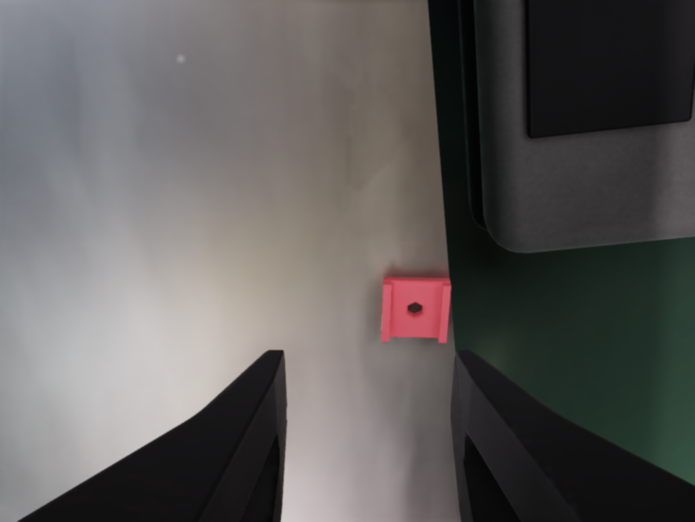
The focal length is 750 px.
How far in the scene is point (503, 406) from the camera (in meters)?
0.095

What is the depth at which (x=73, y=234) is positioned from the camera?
153 mm

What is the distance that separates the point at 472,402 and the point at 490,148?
654 mm

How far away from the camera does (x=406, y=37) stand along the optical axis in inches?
5.24

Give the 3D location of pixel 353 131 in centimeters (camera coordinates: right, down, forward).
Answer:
(0.1, -2.4, 14.1)

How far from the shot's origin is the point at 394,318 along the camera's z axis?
6.19 inches

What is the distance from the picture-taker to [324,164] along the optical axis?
0.474ft

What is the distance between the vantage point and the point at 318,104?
0.139 metres

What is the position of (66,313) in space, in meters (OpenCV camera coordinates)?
(-0.060, 0.011, 0.161)

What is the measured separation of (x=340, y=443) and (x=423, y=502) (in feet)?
0.089

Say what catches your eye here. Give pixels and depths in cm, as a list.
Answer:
- small red clip (395, 294): 15.5 cm

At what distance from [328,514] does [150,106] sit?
107mm

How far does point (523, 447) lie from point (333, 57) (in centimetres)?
8.0

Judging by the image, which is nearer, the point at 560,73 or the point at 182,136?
the point at 182,136

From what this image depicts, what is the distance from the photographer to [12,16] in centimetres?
13.3

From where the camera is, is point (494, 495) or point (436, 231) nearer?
point (494, 495)

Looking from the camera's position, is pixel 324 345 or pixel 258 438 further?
pixel 324 345

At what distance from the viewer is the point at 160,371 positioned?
16.8cm
